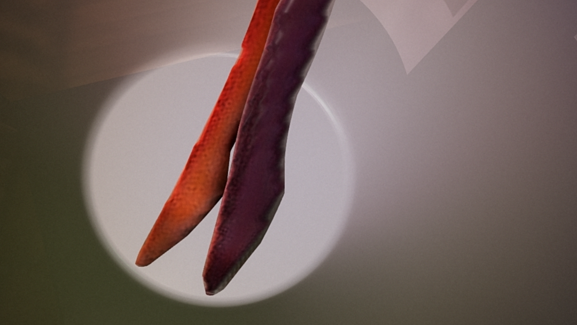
Is the separation between the purple tapered stick at pixel [313, 6] and the camera under 58 cm? Yes or no?
yes
Taking depth into account, what's the distance between pixel [262, 231] and the purple tapered stick at pixel [313, 6]?
approx. 11.9 cm
Depth to pixel [262, 231], please.
approx. 27.0 cm
Can you estimate how far pixel [217, 128] is from pixel [250, 179]?
approx. 3.1 cm
Say how far pixel [238, 204] is from pixel [258, 140].
approx. 3.6 cm
What depth would a depth sensor at the camera report for pixel [255, 121]?
approx. 24.6 cm
Pixel [236, 243] is how far from the camera?
approx. 26.8 cm
